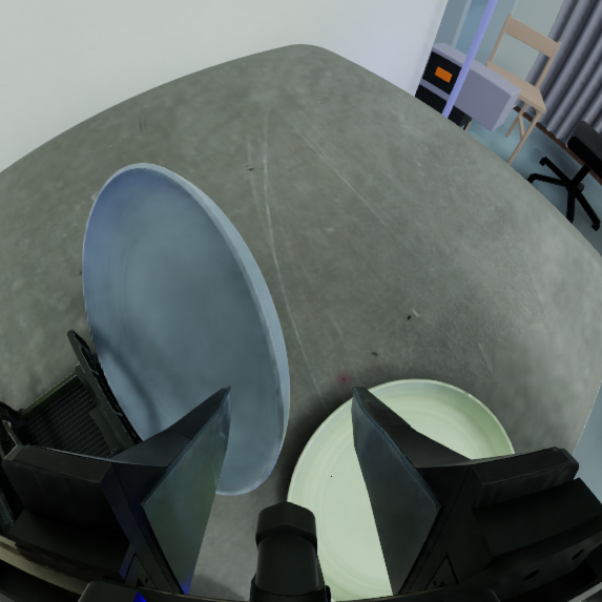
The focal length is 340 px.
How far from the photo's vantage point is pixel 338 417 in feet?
0.810

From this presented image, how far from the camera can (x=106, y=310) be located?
0.237 metres

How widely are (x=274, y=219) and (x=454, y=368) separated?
0.231 meters

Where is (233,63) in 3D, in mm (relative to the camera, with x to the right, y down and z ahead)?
(-119, -427, 506)

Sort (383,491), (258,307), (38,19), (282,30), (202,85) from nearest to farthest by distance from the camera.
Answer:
(383,491) < (258,307) < (38,19) < (202,85) < (282,30)

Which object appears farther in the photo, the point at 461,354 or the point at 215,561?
the point at 461,354

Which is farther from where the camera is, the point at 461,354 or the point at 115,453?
the point at 461,354

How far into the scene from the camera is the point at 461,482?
5.1 cm

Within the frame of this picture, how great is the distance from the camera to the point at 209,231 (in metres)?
0.157

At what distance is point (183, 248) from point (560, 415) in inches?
15.31

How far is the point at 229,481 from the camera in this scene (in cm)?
17.7

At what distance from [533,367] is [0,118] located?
2.418 ft

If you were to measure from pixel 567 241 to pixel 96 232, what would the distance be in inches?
22.79

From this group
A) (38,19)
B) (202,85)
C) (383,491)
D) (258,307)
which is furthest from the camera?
(202,85)

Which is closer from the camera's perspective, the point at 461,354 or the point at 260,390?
the point at 260,390

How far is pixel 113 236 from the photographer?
0.687ft

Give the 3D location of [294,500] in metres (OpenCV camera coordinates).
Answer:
(-0.004, 0.142, 0.216)

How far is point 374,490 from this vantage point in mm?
94

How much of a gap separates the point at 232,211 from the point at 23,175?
0.326 metres

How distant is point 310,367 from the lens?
0.282 m

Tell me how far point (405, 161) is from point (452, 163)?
0.081 metres

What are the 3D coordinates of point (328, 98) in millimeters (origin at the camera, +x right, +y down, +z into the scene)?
(45, -317, 471)

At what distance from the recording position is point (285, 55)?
539 millimetres
